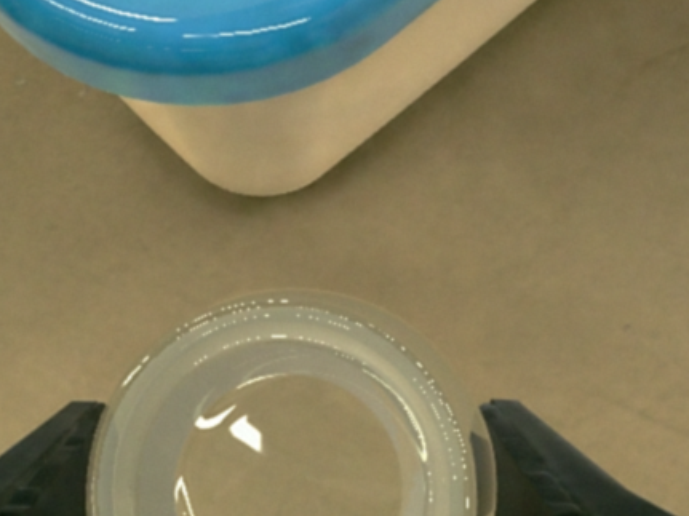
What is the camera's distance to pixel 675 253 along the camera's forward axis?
1.154 ft

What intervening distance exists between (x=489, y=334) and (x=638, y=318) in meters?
0.04

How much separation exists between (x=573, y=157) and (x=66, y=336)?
0.542ft

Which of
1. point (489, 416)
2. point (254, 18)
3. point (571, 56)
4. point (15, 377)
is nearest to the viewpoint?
point (489, 416)

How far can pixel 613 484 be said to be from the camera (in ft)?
0.35

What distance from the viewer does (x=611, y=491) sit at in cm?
10.6

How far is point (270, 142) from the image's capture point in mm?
283

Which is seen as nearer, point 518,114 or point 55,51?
point 55,51

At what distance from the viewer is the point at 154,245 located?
35.0 centimetres

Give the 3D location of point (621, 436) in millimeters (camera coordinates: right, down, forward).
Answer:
(82, 53, 340)

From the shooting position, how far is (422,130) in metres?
0.36

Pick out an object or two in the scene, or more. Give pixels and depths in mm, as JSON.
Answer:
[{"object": "small clear glass beaker", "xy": [251, 492], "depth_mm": 167}]

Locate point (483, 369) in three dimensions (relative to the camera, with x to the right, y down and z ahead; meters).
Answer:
(0.042, 0.034, 0.344)

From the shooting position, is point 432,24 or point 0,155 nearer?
point 432,24

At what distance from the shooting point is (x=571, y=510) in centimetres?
10.0

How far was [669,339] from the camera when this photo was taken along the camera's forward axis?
34.6 centimetres

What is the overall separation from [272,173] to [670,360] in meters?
0.13

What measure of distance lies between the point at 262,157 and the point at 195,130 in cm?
2.5
